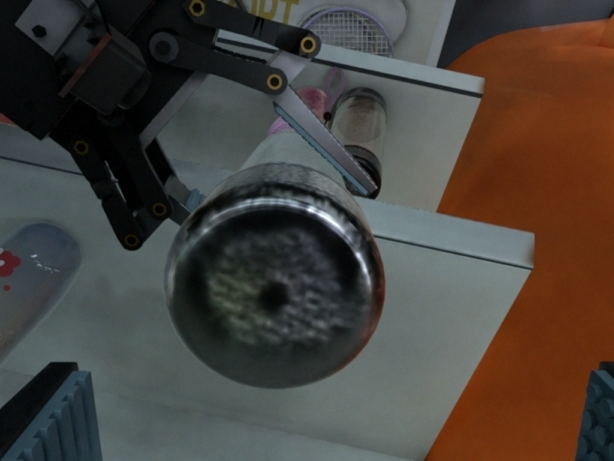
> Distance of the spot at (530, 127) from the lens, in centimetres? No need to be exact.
Estimated at 85 centimetres.
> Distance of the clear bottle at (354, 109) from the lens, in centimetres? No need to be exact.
Estimated at 66 centimetres.
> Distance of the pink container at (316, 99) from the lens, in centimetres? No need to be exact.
Estimated at 69 centimetres.
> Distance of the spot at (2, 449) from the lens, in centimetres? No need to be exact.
Estimated at 7 centimetres.
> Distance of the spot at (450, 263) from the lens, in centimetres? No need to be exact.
Estimated at 41 centimetres.
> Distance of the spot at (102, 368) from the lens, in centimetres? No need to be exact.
Estimated at 57 centimetres.
